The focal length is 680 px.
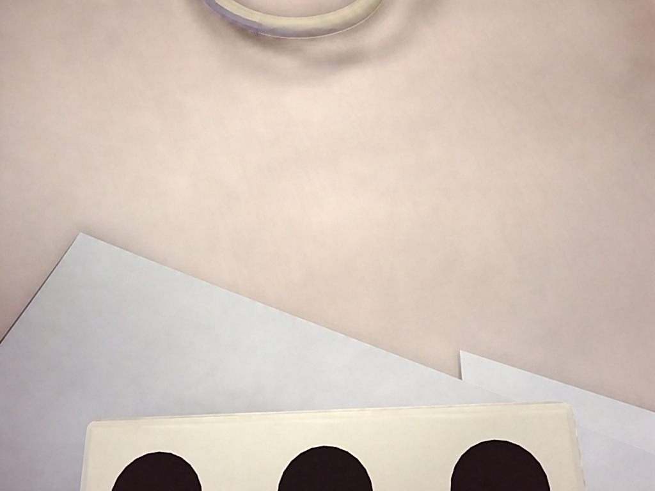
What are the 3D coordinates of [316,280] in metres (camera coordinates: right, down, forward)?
(-0.004, 0.012, 0.226)

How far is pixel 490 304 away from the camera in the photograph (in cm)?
22.0

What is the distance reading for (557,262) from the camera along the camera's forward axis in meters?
0.224

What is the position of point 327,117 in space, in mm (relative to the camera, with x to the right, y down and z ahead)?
(0, -47, 249)

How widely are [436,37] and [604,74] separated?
0.206 ft

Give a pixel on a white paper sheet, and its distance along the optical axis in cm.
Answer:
(590, 412), 20.5 cm

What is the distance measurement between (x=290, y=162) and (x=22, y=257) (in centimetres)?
9.9

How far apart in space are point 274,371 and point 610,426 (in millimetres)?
103

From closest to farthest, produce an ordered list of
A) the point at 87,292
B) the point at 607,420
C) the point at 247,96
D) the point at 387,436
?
the point at 387,436, the point at 607,420, the point at 87,292, the point at 247,96

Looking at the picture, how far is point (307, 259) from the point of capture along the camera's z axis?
0.229 m

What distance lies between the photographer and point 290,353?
0.710 feet

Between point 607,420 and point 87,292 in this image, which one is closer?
point 607,420

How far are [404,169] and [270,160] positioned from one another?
4.8cm

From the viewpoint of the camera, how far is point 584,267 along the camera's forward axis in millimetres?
223

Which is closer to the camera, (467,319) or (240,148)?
(467,319)

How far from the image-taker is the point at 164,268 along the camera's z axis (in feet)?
0.753

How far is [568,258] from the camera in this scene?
225 millimetres

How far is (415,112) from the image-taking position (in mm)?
248
